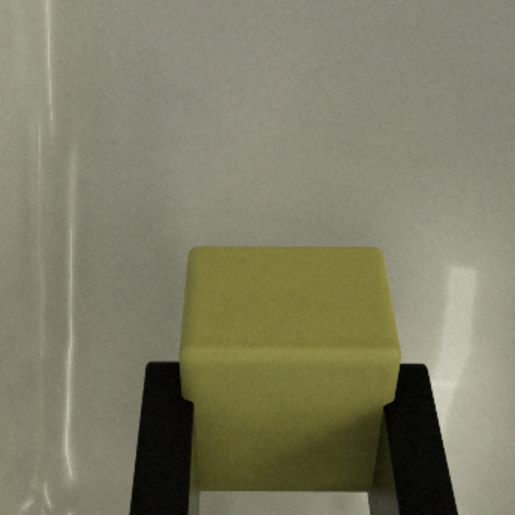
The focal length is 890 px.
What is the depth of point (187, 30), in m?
0.172
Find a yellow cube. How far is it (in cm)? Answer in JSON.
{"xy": [255, 381], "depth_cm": 11.1}
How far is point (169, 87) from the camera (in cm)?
17.7
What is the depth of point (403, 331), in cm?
18.9
